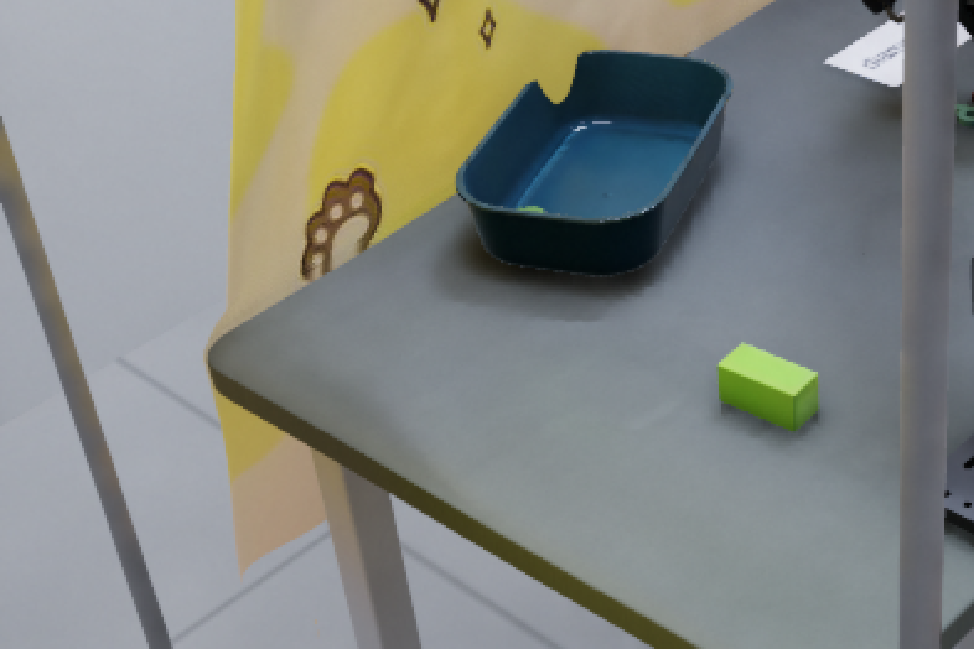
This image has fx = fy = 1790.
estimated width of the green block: 4 cm
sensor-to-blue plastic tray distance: 150 cm
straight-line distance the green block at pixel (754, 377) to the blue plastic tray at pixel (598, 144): 38 cm
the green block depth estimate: 118 cm
